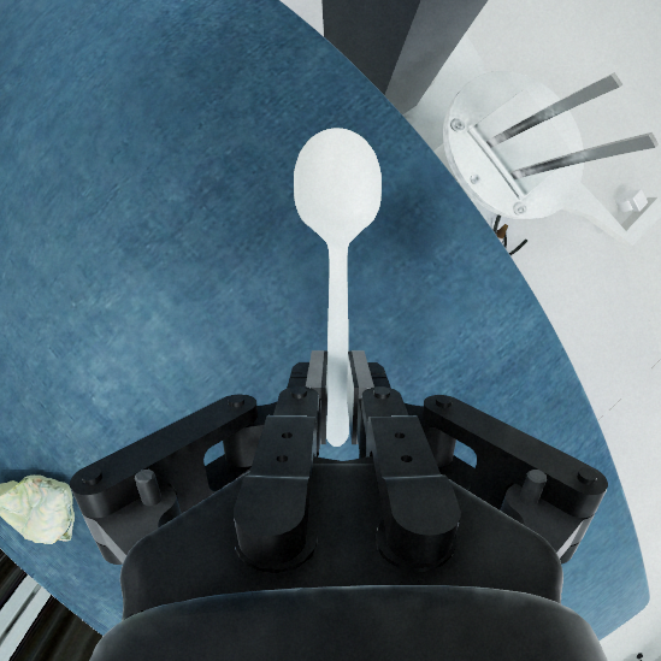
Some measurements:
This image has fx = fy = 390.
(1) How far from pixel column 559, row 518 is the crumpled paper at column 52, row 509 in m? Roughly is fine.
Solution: 0.35 meters.
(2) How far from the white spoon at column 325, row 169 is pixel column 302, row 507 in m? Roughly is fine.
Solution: 0.13 meters.
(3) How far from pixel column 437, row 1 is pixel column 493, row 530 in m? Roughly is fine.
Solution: 0.41 meters.
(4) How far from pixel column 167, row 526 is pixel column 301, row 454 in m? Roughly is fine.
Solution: 0.03 meters.
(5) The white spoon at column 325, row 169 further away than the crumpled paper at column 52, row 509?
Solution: No.
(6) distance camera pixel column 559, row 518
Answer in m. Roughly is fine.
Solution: 0.07 meters.
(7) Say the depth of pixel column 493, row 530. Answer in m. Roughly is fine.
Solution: 0.06 meters.
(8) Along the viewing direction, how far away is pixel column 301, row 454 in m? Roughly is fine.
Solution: 0.08 meters.
